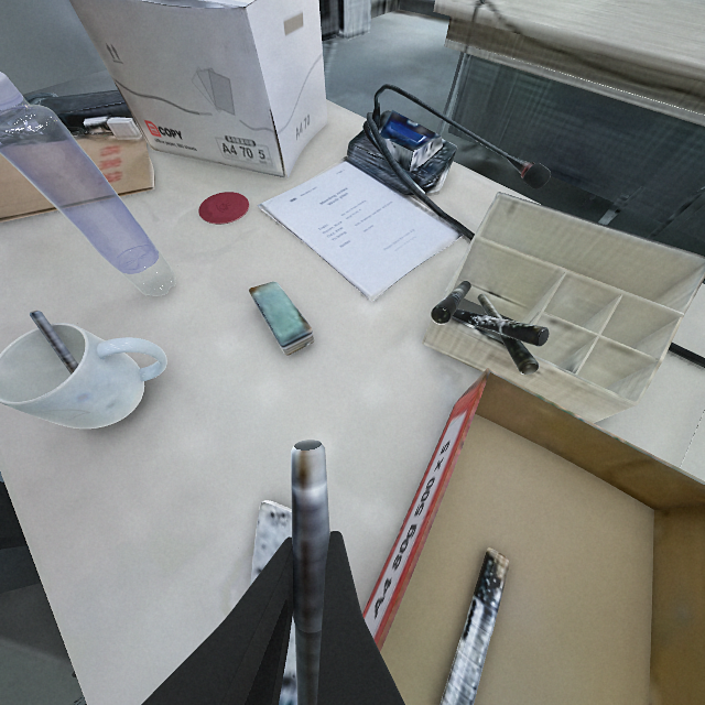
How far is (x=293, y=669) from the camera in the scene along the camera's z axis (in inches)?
8.45

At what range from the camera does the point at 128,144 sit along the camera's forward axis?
0.607 meters

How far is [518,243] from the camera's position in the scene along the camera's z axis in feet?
1.224

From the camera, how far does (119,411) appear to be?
300 mm

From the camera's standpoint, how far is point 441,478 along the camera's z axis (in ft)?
0.806

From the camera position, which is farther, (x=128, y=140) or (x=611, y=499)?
(x=128, y=140)

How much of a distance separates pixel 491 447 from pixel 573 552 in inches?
4.36

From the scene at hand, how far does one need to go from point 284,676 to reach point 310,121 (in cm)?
83.4

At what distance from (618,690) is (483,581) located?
12.4 centimetres

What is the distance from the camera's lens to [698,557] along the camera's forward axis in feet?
0.776

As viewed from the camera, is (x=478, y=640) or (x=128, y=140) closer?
(x=478, y=640)

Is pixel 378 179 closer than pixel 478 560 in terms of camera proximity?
No

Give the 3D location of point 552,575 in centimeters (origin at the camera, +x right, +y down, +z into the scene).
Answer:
(18.5, 20.7, 25.9)

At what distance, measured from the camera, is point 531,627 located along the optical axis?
0.242 meters

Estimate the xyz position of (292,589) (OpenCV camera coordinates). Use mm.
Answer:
(-18, 71, 83)

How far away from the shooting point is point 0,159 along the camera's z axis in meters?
0.580

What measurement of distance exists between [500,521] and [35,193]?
2.979ft
